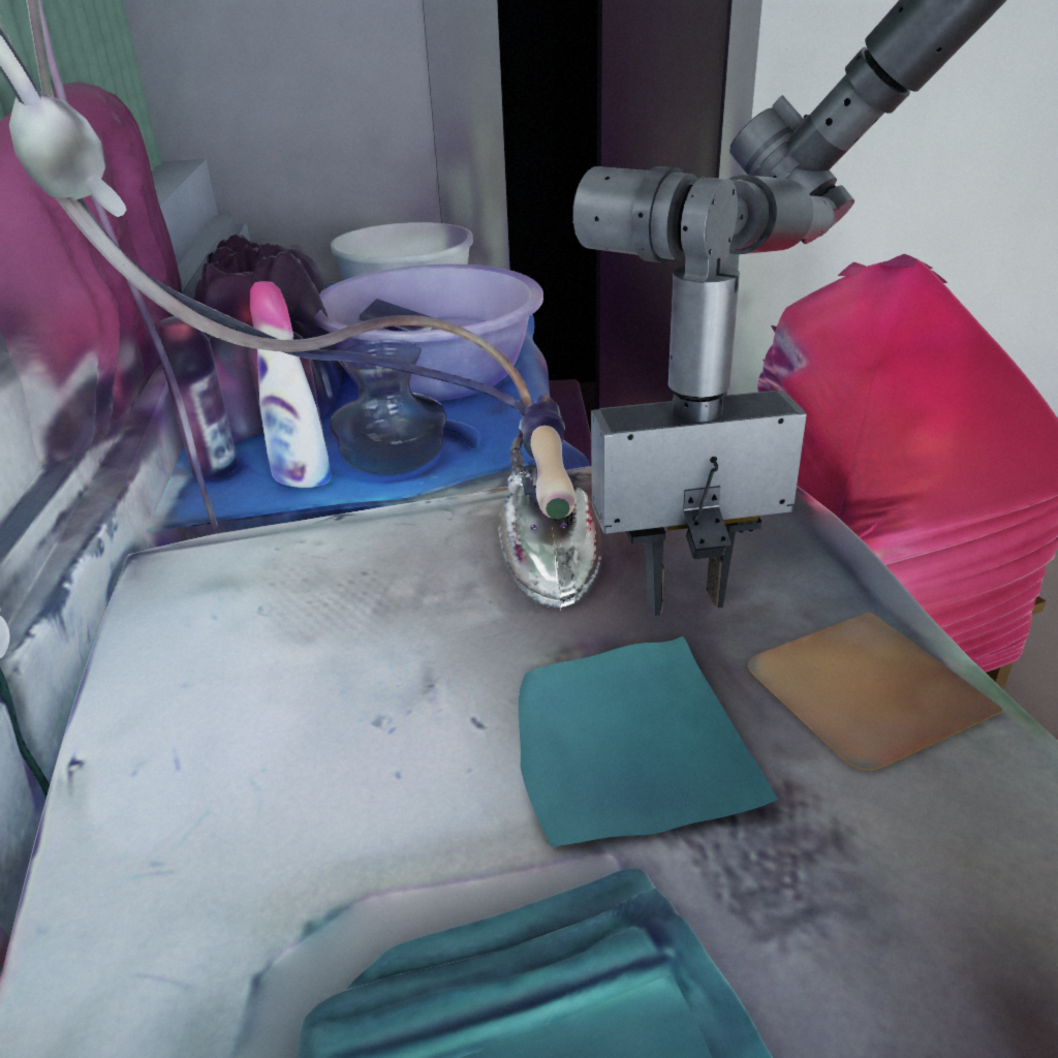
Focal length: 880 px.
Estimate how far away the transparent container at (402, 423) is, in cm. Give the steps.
Real size ~ 15.0 cm
Edges: (333, 413), (442, 430)
Size in the image = sqrt((442 - 333)**2 + (430 - 413)**2) = 110 px
Depth = focal length * real size / size in the image = 880 * 15.0 / 110 = 120.0 cm
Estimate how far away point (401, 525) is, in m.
1.03
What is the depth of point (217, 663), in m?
0.83
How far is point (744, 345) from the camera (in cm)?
253.2
